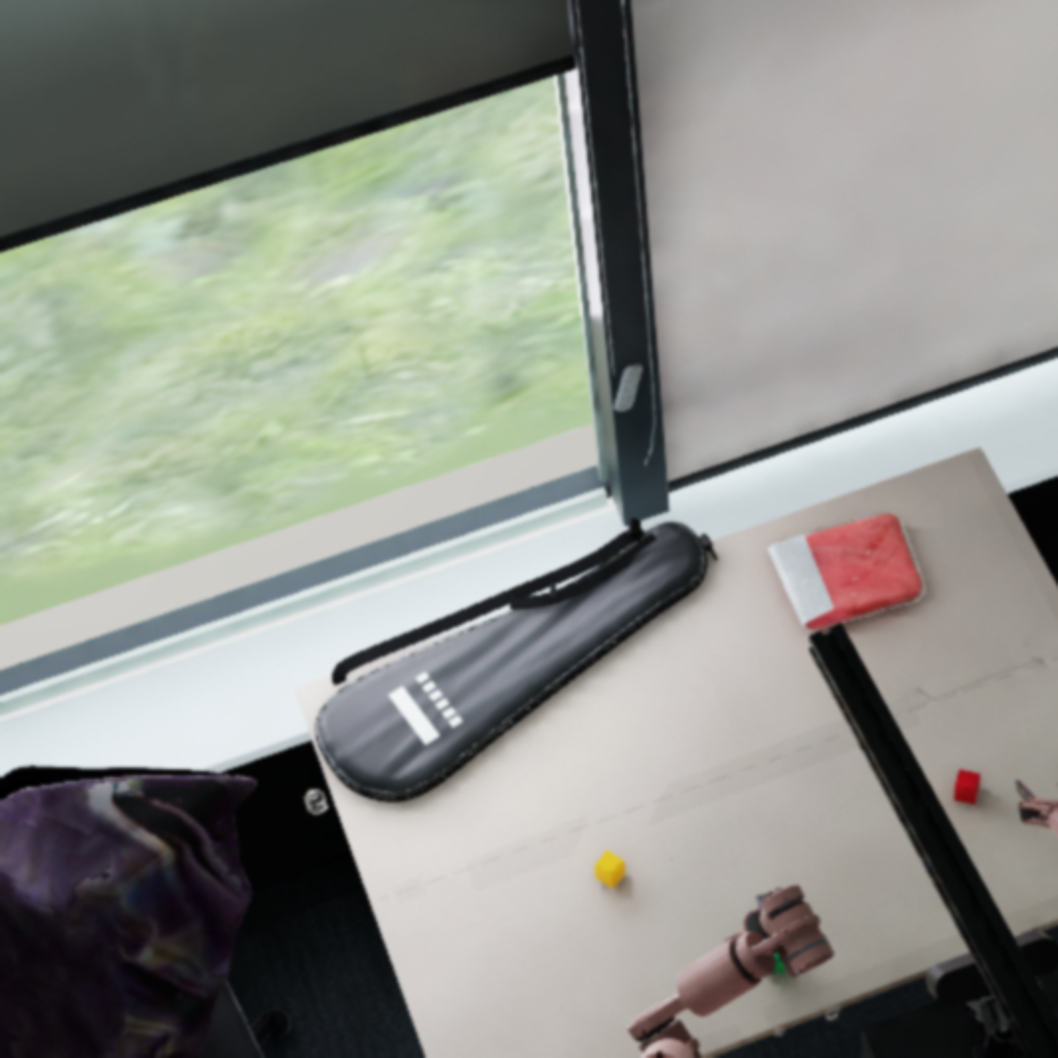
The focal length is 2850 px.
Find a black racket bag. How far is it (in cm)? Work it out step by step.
Location: (370, 718)
Edge pixels: (322, 756), (717, 559)
Apparent span = √((717 - 322)² + (756 - 559)²) = 441 px
Physical span ≈ 67.7 cm
Depth = focal length × physical span / apparent span = 2850 × 67.7 / 441 = 437.5 cm
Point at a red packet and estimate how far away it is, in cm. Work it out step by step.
Location: (865, 550)
Edge pixels: (783, 587), (913, 554)
Apparent span = √((913 - 783)² + (587 - 554)²) = 134 px
Physical span ≈ 20.6 cm
Depth = focal length × physical span / apparent span = 2850 × 20.6 / 134 = 438.1 cm
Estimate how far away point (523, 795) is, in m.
4.20
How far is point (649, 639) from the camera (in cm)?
433.8
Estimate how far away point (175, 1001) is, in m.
4.24
